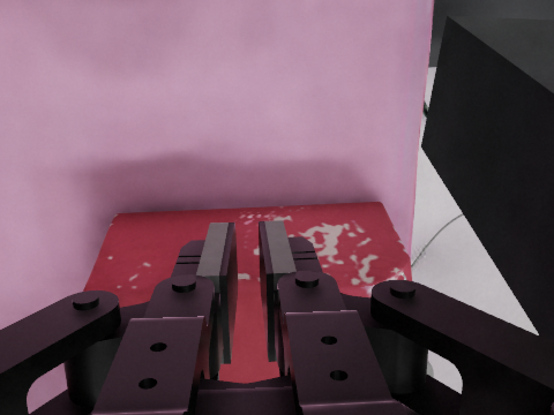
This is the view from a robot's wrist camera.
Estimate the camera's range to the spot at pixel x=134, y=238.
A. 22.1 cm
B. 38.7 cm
A.
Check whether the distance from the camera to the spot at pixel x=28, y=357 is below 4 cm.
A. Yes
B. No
B.
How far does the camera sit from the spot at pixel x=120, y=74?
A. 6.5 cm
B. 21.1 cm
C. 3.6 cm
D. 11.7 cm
B.
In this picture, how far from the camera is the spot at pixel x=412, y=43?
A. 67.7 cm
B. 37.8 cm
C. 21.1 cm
C.
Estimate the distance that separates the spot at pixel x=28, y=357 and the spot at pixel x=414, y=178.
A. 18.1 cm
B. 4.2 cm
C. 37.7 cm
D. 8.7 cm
A.
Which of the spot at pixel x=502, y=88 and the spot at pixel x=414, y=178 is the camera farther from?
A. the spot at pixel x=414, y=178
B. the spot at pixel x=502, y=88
B.
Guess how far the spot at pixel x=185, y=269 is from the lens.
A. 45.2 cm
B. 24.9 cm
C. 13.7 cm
C.
